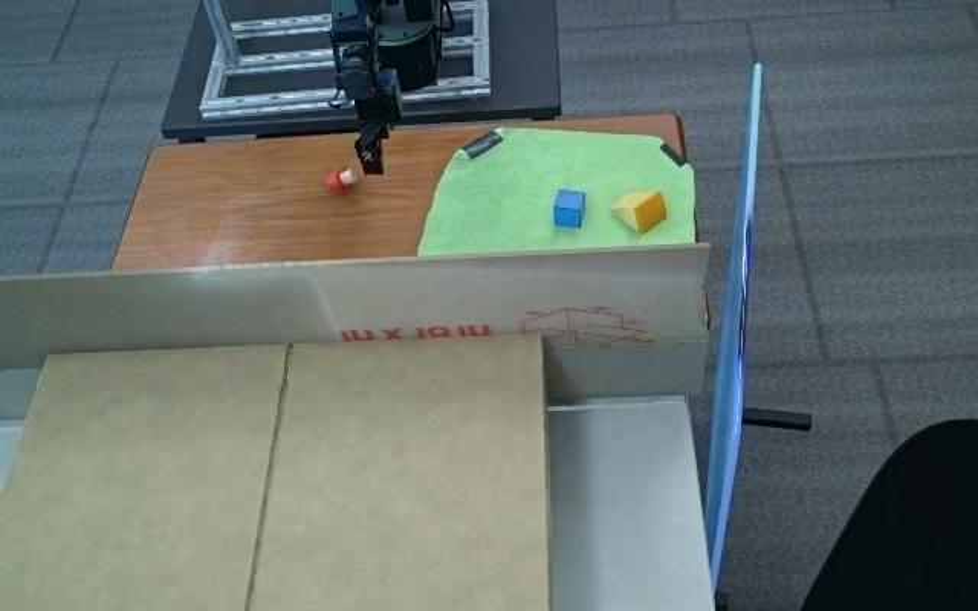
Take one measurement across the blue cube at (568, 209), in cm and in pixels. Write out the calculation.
Actual span ≈ 3.9 cm
Opposite edges: (567, 227), (571, 191)
Span in pixels = sqrt((571 - 567)^2 + (227 - 191)^2) = 36 px
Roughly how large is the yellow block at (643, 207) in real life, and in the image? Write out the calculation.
Actual span ≈ 4.8 cm
Opposite edges: (625, 221), (661, 195)
Span in pixels = sqrt((661 - 625)^2 + (221 - 195)^2) = 44 px
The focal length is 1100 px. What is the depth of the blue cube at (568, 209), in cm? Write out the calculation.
Depth = focal length * actual span / span in pixels = 1100 * 3.9 / 36 = 119.2 cm
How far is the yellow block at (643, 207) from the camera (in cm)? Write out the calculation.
Depth = focal length * actual span / span in pixels = 1100 * 4.8 / 44 = 120.0 cm
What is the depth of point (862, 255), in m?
2.058
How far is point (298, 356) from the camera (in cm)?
108.2
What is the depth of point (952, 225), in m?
2.088
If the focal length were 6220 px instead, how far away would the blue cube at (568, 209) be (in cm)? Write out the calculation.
Depth = focal length * actual span / span in pixels = 6220 * 3.9 / 36 = 673.8 cm
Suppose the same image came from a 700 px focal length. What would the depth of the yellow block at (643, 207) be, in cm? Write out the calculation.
Depth = focal length * actual span / span in pixels = 700 * 4.8 / 44 = 76.4 cm
